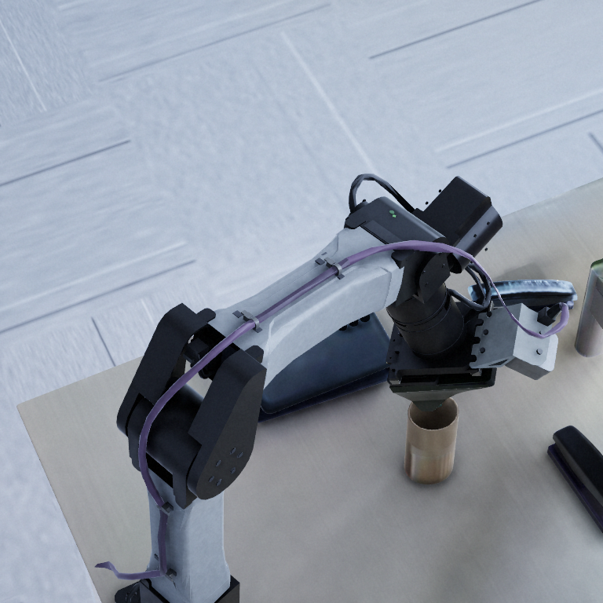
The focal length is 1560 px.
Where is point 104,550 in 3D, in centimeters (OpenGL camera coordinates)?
(-20.2, -25.5, -159.1)

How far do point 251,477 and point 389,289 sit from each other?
43.0 cm

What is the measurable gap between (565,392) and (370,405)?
21.3 centimetres

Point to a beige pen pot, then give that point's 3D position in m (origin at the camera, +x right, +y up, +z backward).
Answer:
(422, 445), at (0.122, -0.145, -1.570)

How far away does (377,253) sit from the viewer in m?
1.27

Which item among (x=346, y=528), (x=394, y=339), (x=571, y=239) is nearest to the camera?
(x=394, y=339)

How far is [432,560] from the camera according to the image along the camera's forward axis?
1578mm

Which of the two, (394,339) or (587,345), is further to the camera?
(587,345)

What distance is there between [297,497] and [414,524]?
0.410 feet

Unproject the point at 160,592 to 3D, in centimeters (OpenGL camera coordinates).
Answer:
(-12.5, -25.8, -138.3)

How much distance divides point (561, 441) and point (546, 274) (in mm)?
255

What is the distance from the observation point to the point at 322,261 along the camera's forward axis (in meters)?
1.25

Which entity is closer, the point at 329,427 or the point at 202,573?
the point at 202,573

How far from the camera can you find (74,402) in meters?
1.70

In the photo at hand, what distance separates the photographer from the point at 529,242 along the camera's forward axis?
1825 millimetres

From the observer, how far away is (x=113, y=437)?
1.67m

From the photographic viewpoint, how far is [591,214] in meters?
1.85

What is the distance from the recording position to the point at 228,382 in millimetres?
1154
